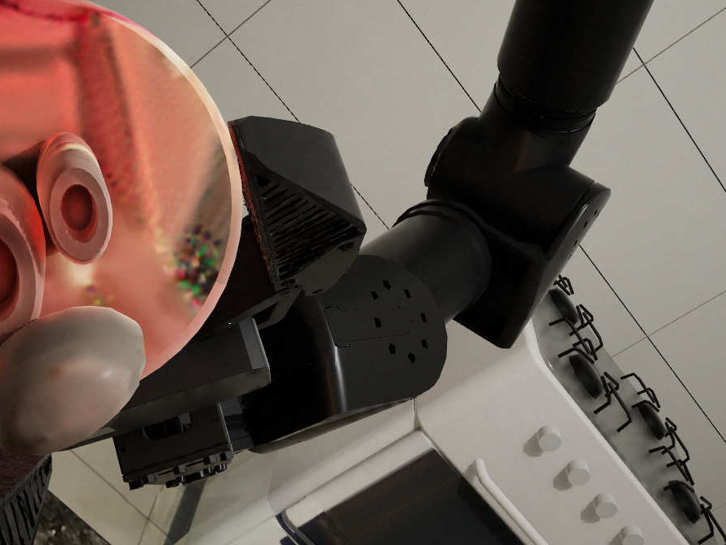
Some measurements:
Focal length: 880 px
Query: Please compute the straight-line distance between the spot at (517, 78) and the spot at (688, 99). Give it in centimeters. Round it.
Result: about 138 cm
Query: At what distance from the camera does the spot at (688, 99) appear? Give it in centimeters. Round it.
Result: about 183 cm
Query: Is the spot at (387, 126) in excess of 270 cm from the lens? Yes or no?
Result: no
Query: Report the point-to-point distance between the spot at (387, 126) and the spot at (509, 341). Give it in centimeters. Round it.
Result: about 131 cm
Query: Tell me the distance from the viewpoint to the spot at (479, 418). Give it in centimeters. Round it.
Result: about 143 cm
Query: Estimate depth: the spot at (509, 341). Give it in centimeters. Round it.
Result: about 63 cm
